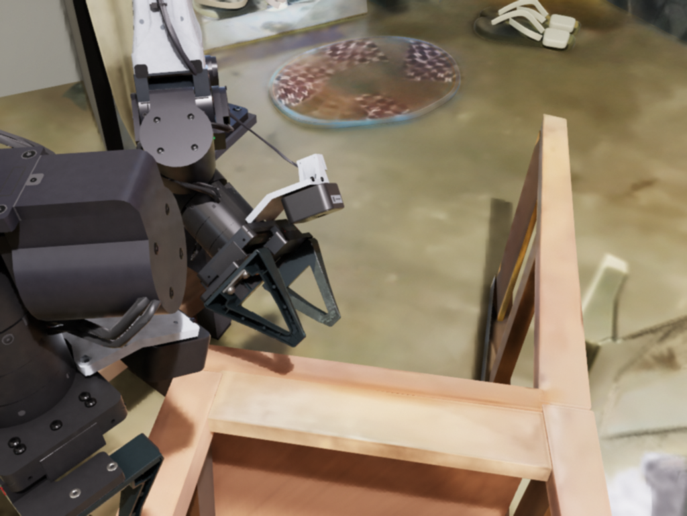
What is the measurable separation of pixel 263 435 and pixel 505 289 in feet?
1.97

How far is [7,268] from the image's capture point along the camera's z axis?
316mm

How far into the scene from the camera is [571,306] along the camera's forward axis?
0.77 m

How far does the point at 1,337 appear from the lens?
0.34m

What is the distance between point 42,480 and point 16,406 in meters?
0.04

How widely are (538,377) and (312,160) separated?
291 mm

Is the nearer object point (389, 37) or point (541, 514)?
point (541, 514)

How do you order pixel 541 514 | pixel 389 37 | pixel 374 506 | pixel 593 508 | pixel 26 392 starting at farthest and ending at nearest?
pixel 389 37 > pixel 374 506 > pixel 541 514 > pixel 593 508 > pixel 26 392

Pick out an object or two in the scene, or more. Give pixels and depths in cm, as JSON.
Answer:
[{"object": "doormat", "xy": [331, 92], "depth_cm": 173.5}, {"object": "flip flop", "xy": [522, 32], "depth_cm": 191.4}]

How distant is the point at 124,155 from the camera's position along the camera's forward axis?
0.32m

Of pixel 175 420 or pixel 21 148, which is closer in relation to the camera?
pixel 21 148

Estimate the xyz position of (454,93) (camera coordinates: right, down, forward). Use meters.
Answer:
(0.259, -0.384, 1.742)

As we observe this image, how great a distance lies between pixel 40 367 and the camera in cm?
36.0

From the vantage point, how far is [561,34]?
1.91m

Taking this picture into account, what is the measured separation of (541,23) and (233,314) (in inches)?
65.25

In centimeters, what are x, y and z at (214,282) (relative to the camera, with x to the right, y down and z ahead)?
(-10.4, 2.0, 60.0)

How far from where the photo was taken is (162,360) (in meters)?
0.41

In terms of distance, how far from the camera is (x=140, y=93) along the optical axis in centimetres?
66.1
